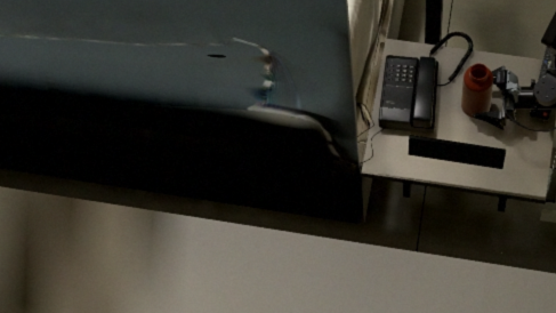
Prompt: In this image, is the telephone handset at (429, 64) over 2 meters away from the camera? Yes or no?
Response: yes

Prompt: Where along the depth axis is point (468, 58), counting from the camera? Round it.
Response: approx. 3.9 meters

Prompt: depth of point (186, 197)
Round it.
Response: approx. 4.2 meters

